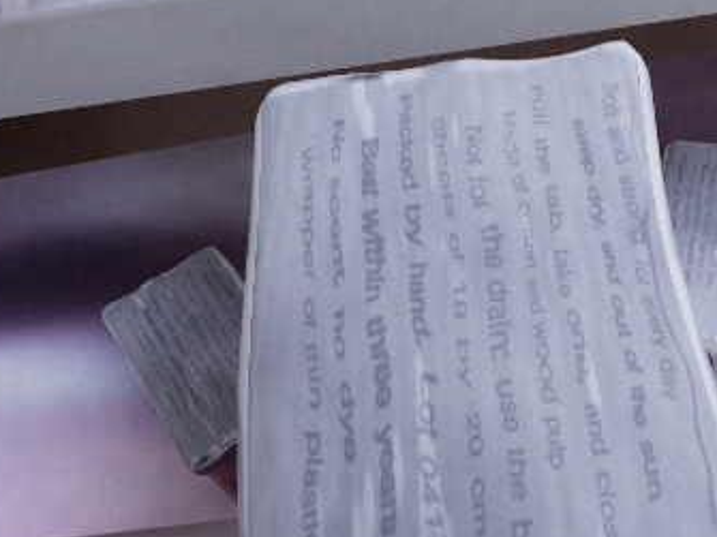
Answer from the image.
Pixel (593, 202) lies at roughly 137 millimeters from the camera.
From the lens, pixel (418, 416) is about 123 millimeters away.
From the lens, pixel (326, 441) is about 123 millimeters away.
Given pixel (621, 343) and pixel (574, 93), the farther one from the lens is pixel (574, 93).
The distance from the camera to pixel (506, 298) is 131 millimeters.
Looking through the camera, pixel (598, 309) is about 128 millimeters away.
